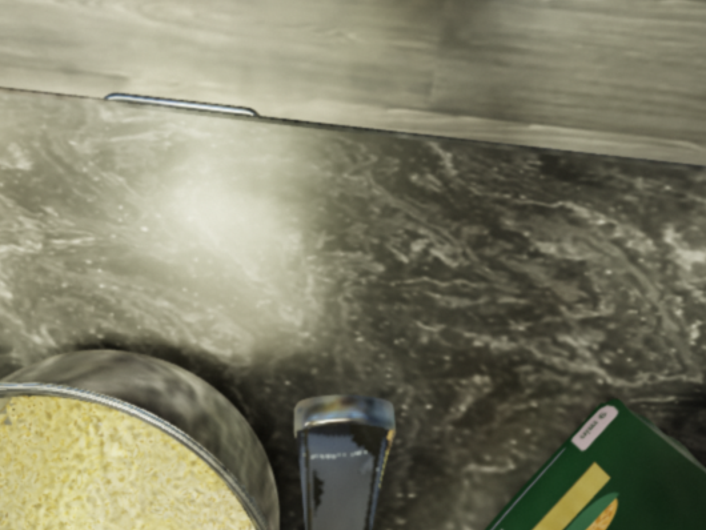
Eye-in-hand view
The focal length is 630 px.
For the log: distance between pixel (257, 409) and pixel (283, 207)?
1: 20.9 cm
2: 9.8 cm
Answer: 2
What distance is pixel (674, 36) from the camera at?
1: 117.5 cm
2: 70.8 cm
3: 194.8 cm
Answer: 1
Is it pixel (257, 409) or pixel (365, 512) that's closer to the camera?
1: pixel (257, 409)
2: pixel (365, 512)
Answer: 2
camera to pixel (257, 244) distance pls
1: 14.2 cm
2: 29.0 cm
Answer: 2
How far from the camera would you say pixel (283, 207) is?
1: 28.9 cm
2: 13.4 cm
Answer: 1
